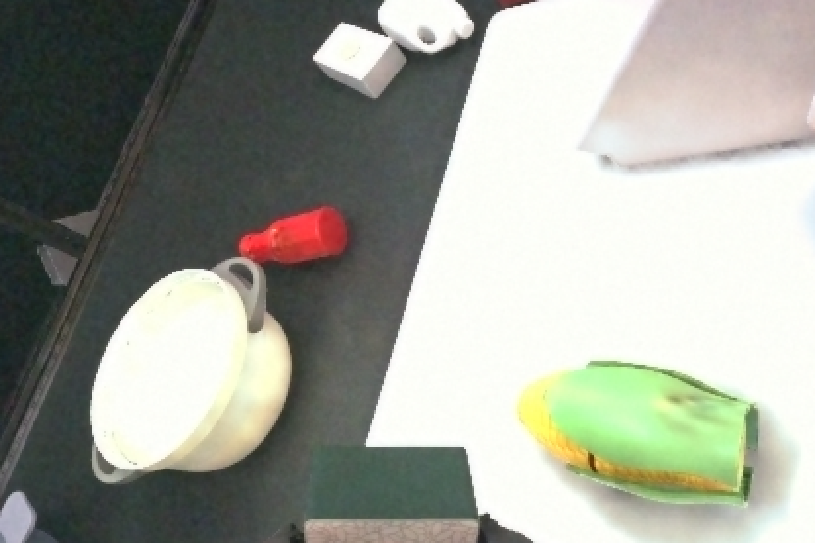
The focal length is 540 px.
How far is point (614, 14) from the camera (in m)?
0.224
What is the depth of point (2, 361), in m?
0.466
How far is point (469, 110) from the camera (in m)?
0.331
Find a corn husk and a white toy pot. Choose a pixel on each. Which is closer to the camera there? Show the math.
Corn husk: at (592, 406), depth ~ 18.3 cm
White toy pot: at (206, 349), depth ~ 37.4 cm
Comparison: 18.3 < 37.4
Answer: corn husk
